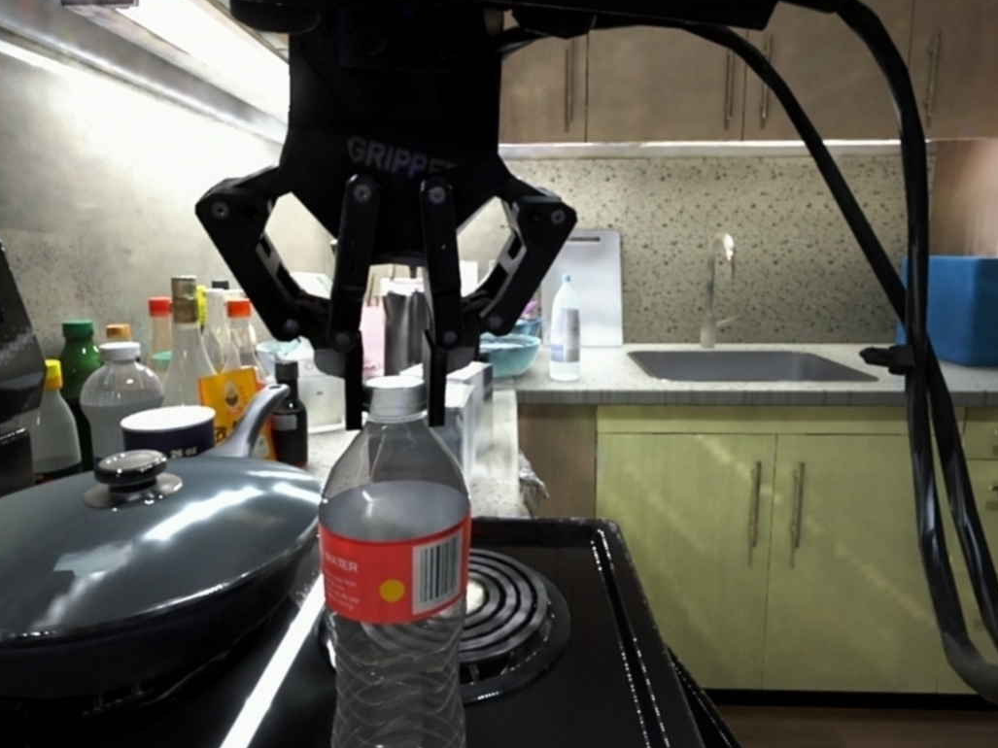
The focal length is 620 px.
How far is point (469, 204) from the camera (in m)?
0.227
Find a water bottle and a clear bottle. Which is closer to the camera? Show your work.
Water bottle: pixel (566, 358), depth ≈ 145.2 cm
Clear bottle: pixel (395, 531), depth ≈ 24.0 cm
Compare the depths: 24.0 < 145.2
Closer: clear bottle
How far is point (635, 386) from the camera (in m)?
1.408
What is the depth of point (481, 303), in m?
0.249
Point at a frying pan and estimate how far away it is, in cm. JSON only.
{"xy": [189, 641], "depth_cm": 35.8}
